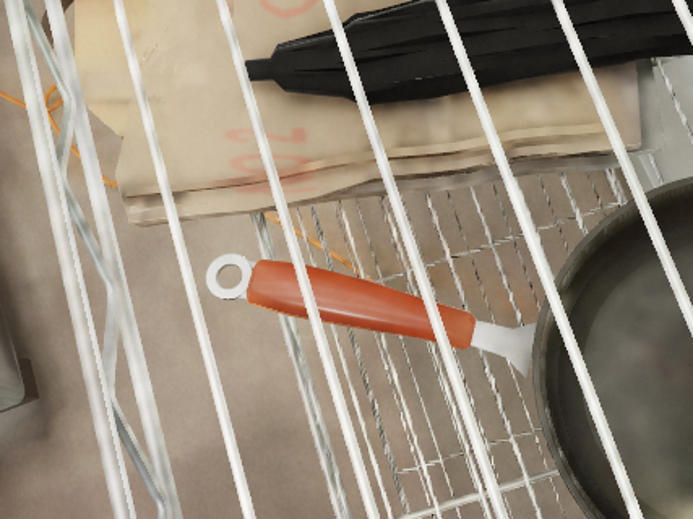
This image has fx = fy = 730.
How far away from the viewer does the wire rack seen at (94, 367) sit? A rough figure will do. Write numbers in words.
twenty centimetres

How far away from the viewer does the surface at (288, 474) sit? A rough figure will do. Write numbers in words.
one hundred sixteen centimetres

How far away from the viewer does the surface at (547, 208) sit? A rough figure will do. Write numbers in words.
one hundred nineteen centimetres

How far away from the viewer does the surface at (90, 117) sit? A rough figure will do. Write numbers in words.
one hundred thirty-five centimetres

